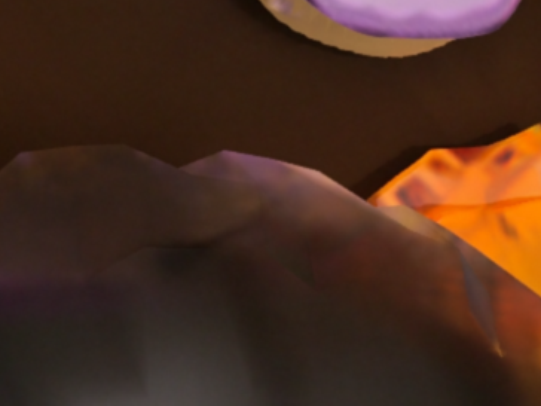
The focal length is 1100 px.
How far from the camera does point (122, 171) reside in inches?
2.76

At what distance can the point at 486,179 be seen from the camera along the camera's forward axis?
8.36 inches

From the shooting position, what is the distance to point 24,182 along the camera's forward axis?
0.227 feet

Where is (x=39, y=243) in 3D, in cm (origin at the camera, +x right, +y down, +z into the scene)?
(-1.3, 0.2, 6.3)

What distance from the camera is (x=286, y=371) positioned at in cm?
6.3

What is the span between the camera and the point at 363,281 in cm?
6.6

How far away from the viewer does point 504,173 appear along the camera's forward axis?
21.3 cm

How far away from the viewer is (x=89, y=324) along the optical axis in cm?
6.0

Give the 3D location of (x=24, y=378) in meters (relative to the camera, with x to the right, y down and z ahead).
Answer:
(-0.013, 0.009, 0.059)

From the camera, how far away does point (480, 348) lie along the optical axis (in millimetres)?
69

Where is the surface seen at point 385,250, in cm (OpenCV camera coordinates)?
(0.7, 0.3, 7.0)

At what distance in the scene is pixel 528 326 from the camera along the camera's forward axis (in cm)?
7.5
